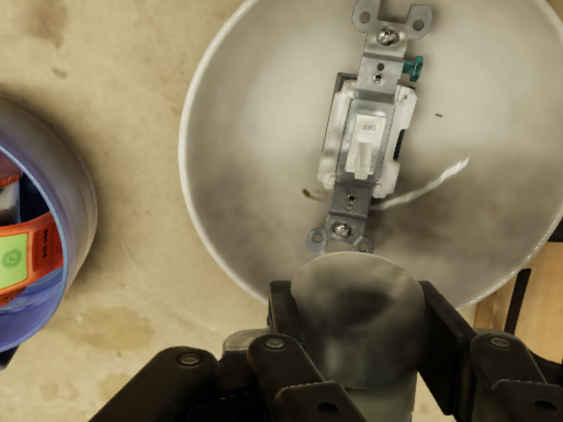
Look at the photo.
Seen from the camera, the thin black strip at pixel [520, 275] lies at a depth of 215 mm.
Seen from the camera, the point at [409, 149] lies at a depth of 241 mm.
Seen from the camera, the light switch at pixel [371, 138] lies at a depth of 215 mm.
